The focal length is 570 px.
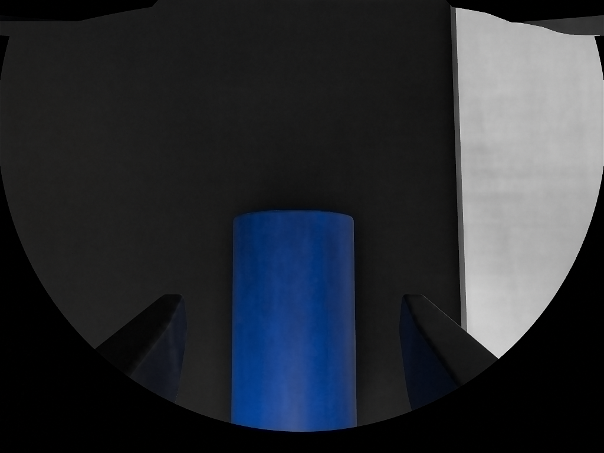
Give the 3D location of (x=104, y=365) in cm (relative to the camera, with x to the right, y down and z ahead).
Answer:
(-0.6, 0.4, 1.7)

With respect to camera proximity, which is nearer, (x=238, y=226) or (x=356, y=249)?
(x=238, y=226)

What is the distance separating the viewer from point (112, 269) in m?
0.17

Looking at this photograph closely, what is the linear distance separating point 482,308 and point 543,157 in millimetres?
49

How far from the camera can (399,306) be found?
0.17 metres

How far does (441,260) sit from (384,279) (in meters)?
0.02

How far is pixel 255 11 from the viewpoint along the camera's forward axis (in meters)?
0.18

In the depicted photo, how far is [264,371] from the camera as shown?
0.14 m

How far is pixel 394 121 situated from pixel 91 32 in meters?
0.10

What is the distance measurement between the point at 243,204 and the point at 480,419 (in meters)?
0.16

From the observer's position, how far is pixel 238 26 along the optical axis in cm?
18.4

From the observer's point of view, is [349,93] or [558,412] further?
[349,93]

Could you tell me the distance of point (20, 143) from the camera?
179mm

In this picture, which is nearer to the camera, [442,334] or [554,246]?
[442,334]

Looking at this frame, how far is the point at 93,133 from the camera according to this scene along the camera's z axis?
0.18 metres

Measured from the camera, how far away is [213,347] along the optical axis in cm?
17.2

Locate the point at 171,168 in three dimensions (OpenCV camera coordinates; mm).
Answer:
(-40, -18, 178)

